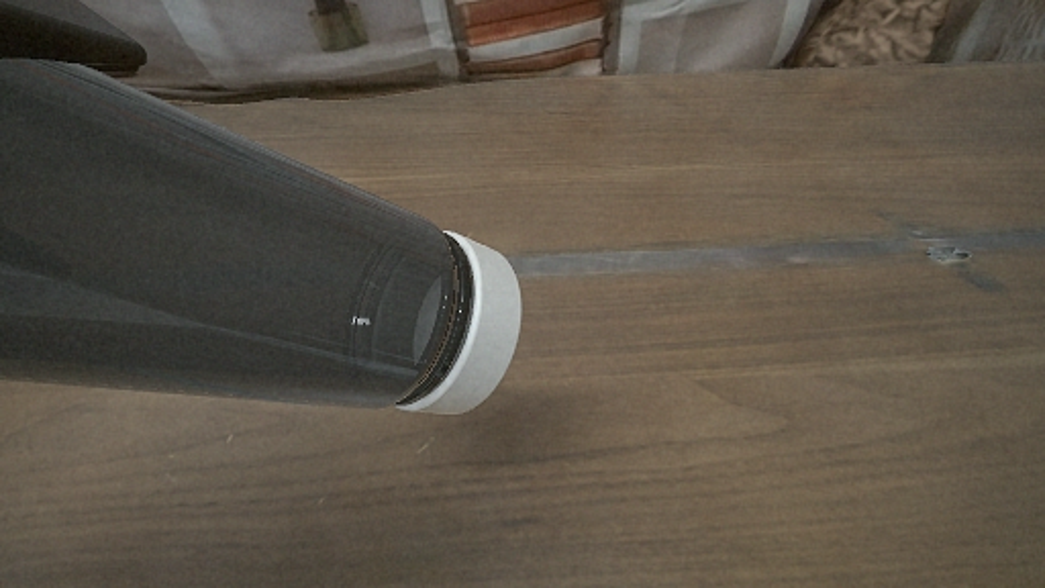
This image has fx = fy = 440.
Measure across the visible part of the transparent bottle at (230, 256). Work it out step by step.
True size ≈ 3.3 cm
Edges: (219, 397), (240, 134)
Apparent size = √((240 − 219)² + (397 − 134)²) = 264 px
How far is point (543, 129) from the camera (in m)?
0.36
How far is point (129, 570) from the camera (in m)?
0.15
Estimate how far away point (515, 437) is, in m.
0.18
